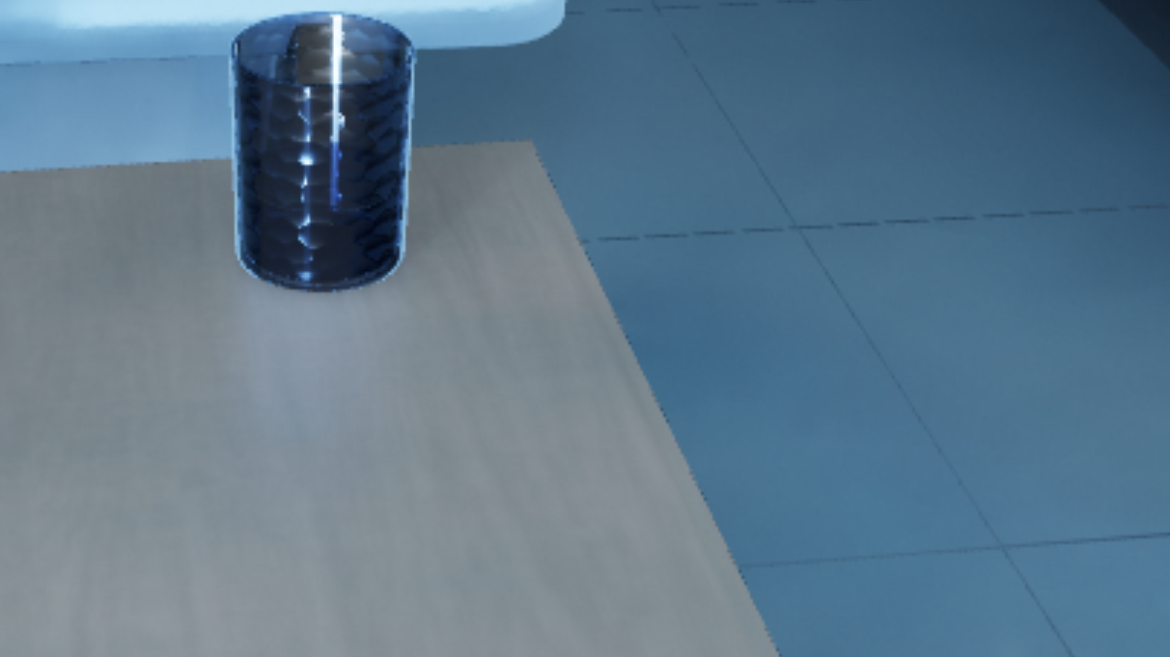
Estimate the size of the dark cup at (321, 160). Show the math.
Real size ≈ 12.3 cm
Endpoints: (321, 11), (321, 292)
Apparent size = 292 − 11 = 281 px
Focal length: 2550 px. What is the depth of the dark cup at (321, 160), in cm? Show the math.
Depth = focal length × real size / apparent size = 2550 × 12.3 / 281 = 111.6 cm
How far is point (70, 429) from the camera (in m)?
1.00
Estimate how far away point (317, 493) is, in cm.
95.9
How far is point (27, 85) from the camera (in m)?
1.56
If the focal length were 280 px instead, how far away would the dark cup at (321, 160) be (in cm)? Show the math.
Depth = focal length × real size / apparent size = 280 × 12.3 / 281 = 12.3 cm
